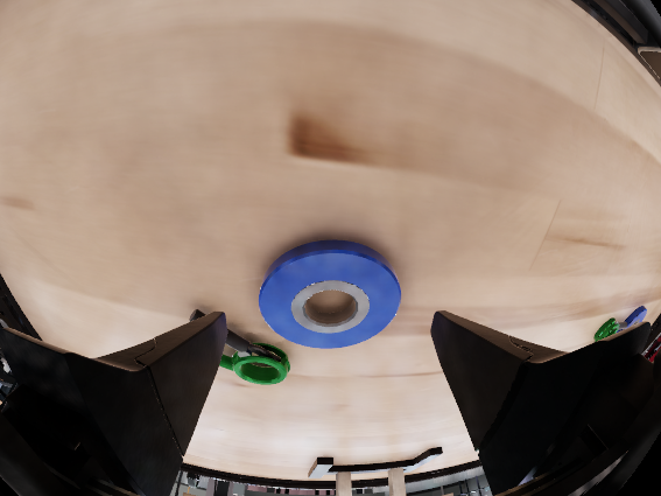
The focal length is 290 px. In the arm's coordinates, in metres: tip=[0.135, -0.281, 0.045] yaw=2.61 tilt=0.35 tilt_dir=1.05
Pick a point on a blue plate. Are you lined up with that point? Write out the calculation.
Blue plate: at (371, 306)
Going straight down, the gripper lands at: (329, 282)
Offset right in the image ~ 0.019 m
Offset up in the image ~ -0.006 m
Image right, in the arm's axes = (cos(yaw), sin(yaw)) = (cos(2.61), sin(2.61)) = (-0.862, 0.507)
Image up, in the arm's axes = (-sin(yaw), cos(yaw)) = (-0.507, -0.862)
Move = offset right * image right + offset up * image up = 0.019 * (-0.862, 0.507) + (-0.006) * (-0.507, -0.862) = (-0.013, 0.015) m
Goal = tip + move = (0.135, -0.281) + (-0.013, 0.015) = (0.122, -0.266) m
Distance to move = sqrt((-0.013)**2 + 0.015**2) = 0.01985 m
Lined up (within 0.02 m)? 0.01985 < 0.02, so yes
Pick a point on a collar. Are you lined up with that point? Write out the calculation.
Collar: at (267, 378)
Going straight down, the gripper lands at: (329, 282)
Offset right in the image ~ -0.034 m
Offset up in the image ~ -0.073 m
Image right, in the arm's axes = (cos(yaw), sin(yaw)) = (cos(2.61), sin(2.61)) = (-0.862, 0.507)
Image up, in the arm's axes = (-sin(yaw), cos(yaw)) = (-0.507, -0.862)
Move = offset right * image right + offset up * image up = -0.034 * (-0.862, 0.507) + (-0.073) * (-0.507, -0.862) = (0.066, 0.046) m
Goal = tip + move = (0.135, -0.281) + (0.066, 0.046) = (0.201, -0.235) m
Distance to move = sqrt(0.066**2 + 0.046**2) = 0.080 m
Lined up (within 0.02 m)? 0.080 >= 0.02, so no
